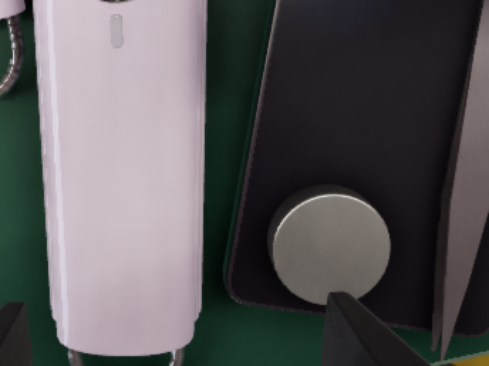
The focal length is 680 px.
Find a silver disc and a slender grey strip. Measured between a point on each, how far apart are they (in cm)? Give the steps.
Silver disc: at (319, 237), depth ≈ 17.4 cm
Slender grey strip: at (485, 73), depth ≈ 17.2 cm
Difference across the image ≈ 5.9 cm
Depth difference = 17.4 − 17.2 = 0.2 cm
Straight-line distance = √(difference across the image² + depth difference²) = √(5.9² + 0.2²) = 5.9 cm
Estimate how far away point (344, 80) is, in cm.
17.6
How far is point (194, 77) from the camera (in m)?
0.155
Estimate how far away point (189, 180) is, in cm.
16.2
